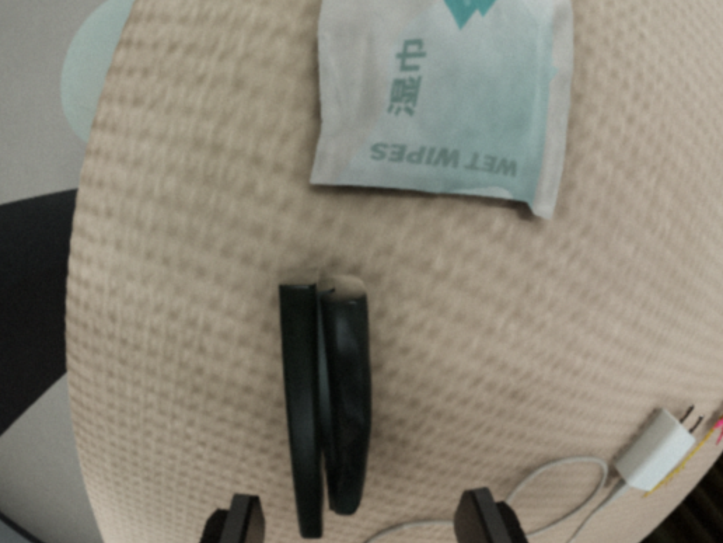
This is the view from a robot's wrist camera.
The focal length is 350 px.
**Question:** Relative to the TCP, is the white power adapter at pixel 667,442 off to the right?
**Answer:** Yes.

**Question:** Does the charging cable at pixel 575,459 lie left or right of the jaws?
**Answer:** My answer: right.

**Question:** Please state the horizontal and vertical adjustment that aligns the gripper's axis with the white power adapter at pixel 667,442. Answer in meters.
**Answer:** Go 0.200 meters to the right and 0.045 meters down.

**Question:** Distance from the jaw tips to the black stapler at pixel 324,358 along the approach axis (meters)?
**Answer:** 0.035 meters or so.

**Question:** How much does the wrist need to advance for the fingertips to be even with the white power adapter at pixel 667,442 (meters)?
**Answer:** Approximately 0.032 meters.

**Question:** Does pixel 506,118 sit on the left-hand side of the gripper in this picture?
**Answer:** No.

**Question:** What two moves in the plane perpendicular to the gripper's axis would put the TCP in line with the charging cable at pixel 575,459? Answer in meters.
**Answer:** The in-plane displacement from the gripper axis to the charging cable at pixel 575,459 amounts to 0.137 meters to the right and 0.058 meters down.

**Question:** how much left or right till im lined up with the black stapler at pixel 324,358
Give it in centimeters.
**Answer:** Something like 1.2 centimeters to the left.

